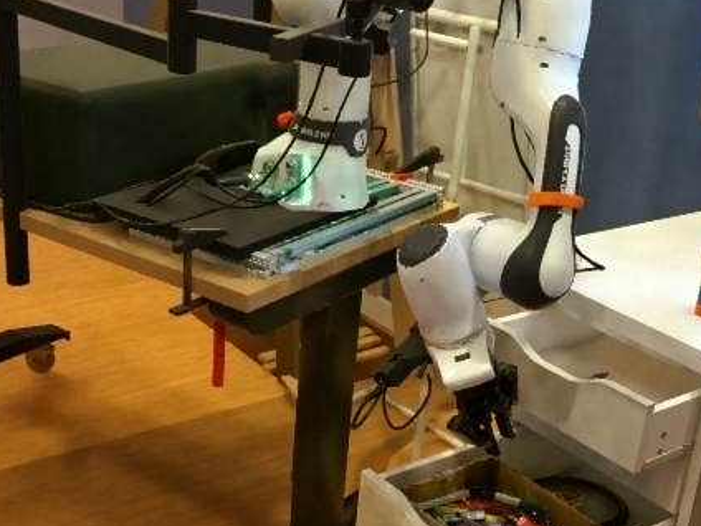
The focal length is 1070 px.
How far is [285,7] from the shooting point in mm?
1557

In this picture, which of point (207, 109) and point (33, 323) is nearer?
point (207, 109)

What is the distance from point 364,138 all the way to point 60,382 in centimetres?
137.8

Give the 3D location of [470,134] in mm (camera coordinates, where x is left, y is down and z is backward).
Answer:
(-278, -297, -2490)

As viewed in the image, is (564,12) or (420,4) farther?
(564,12)

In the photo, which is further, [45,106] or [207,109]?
[207,109]

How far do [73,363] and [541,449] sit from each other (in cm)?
148.6

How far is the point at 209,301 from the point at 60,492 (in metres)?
0.93

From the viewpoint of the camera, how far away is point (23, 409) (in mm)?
2583

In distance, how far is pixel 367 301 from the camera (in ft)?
10.66

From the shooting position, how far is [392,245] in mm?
1790

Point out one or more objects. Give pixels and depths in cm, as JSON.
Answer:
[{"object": "black ring", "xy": [567, 480], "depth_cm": 179.4}]

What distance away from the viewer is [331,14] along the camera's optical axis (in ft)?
5.14

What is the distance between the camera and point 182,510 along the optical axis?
2237mm

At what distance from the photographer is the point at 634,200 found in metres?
2.40

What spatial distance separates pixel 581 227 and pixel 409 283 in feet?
4.32

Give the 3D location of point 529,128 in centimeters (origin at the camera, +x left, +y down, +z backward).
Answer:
(-21.7, -16.3, -130.2)

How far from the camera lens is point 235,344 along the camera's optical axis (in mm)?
2996
